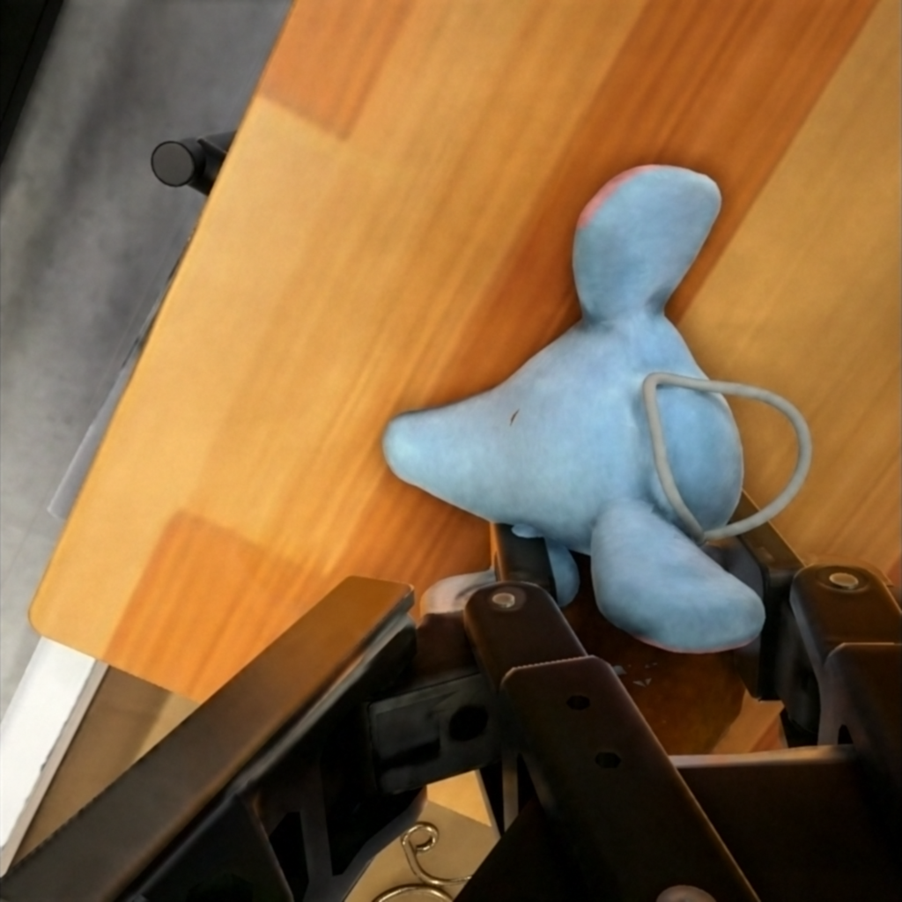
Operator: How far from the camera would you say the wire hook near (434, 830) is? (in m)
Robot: Around 0.322 metres.
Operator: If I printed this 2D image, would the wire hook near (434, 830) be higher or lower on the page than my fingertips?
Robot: In the 2D image, the wire hook near (434, 830) appears lower than the fingertips.
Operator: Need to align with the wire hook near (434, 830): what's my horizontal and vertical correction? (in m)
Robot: Approximately 0.032 metres to the left and 0.159 metres down.
